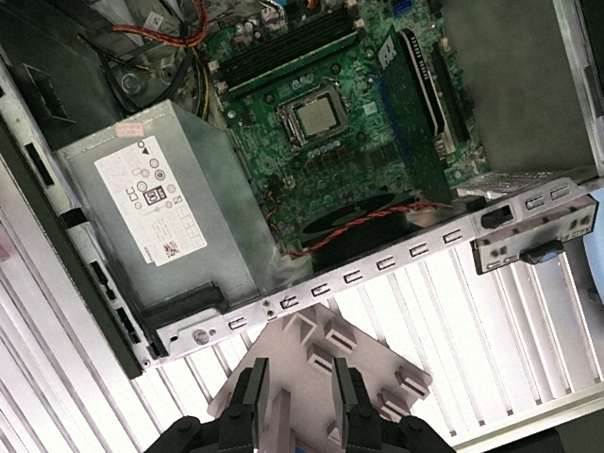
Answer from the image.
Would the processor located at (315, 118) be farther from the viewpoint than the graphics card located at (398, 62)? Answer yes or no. Yes
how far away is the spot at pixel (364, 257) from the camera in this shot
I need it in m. 0.195 meters
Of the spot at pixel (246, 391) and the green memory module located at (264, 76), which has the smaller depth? The spot at pixel (246, 391)
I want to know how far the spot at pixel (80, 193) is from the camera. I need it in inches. 7.8 inches
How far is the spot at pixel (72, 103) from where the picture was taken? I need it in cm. 24.9 centimeters
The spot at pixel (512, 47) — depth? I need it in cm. 24.6 centimeters
